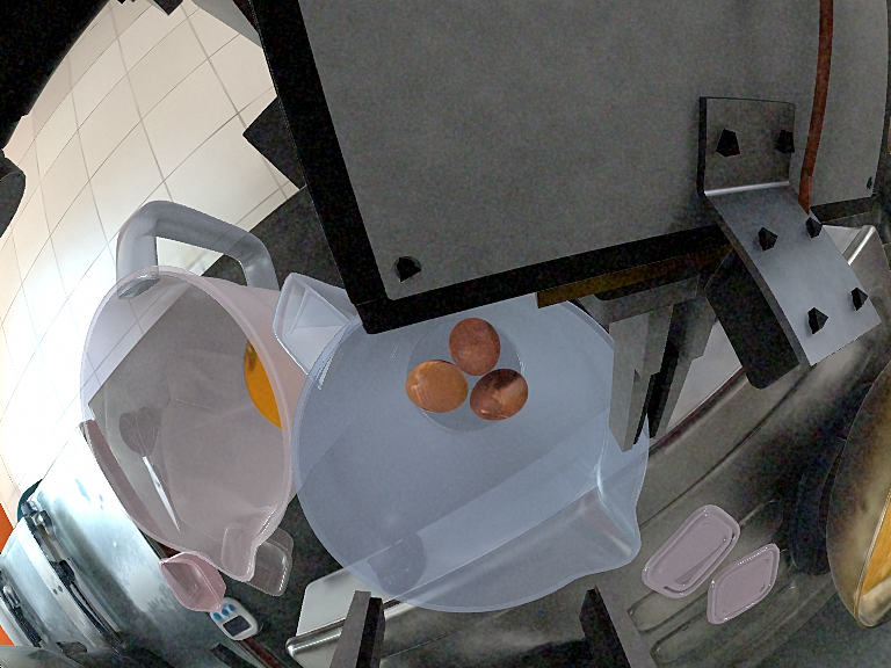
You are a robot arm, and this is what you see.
what correction lines the end effector up with the clear lid at (744, 592)? horizontal and vertical
Report lengths in mm. Leave out the unit. Count right and up as positive. Answer: 268, -195
what correction lines the end effector up with the spot at (700, 310)? horizontal and vertical
Report lengths in mm. Leave out the unit. Positive means right and up. Answer: 58, 77
what correction lines the end effector up with the spot at (405, 636)? horizontal and vertical
Report lengths in mm. Leave out the unit. Positive means right and up. Answer: -42, -195
